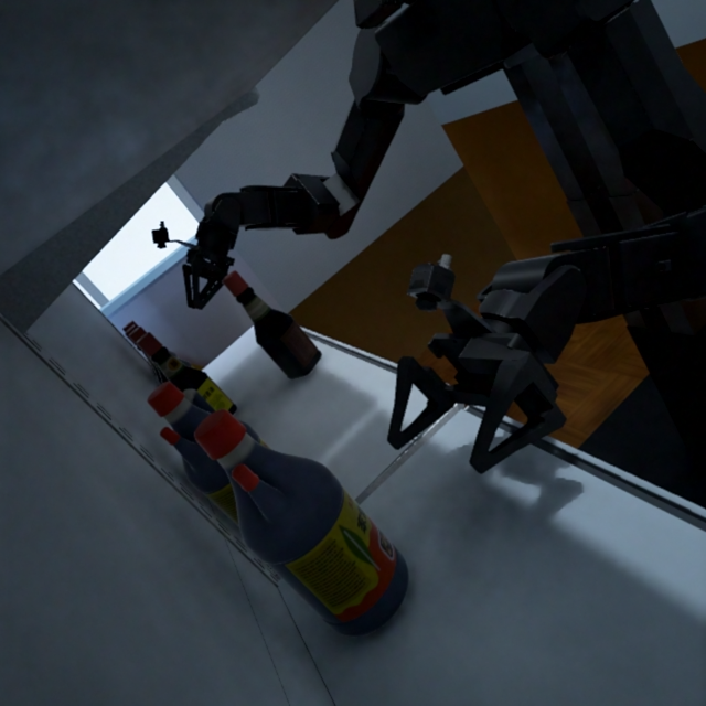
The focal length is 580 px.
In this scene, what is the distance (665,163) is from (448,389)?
379 mm

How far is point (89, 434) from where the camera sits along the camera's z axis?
43.7 centimetres

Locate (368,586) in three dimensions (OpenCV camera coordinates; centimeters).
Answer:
(1.3, 18.4, 46.2)

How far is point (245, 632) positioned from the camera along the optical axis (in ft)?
1.303

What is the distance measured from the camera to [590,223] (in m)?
1.002

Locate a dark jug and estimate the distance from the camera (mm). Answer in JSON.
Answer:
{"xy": [361, 594], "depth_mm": 460}

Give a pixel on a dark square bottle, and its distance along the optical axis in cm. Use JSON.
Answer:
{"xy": [303, 355], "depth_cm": 99.1}

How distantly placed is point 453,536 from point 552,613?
0.120m

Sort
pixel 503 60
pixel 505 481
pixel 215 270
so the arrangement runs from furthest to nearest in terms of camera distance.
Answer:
pixel 215 270, pixel 503 60, pixel 505 481

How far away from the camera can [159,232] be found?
3.240 ft

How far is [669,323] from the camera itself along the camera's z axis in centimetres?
102.5

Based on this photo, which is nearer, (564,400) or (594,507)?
(594,507)

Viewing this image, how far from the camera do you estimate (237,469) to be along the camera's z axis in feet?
1.325

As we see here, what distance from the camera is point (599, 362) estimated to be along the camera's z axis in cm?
203.4

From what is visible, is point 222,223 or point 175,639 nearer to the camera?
point 175,639

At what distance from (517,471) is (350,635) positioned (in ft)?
0.665

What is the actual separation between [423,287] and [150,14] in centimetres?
35.2

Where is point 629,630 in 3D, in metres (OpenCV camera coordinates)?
(0.174, 0.175, 0.368)

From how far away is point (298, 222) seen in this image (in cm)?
113.5
